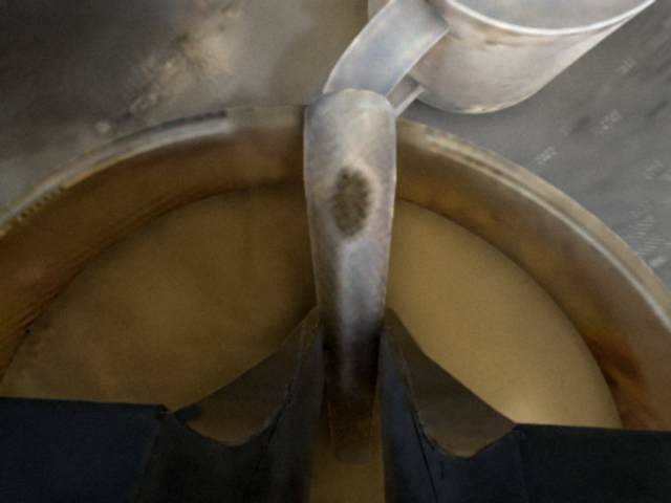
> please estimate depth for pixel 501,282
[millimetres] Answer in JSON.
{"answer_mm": 150}
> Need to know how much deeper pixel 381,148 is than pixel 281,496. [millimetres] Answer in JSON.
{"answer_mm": 28}
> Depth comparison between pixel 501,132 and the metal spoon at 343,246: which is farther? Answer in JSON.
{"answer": "pixel 501,132"}
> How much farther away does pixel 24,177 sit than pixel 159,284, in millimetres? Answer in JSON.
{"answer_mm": 51}
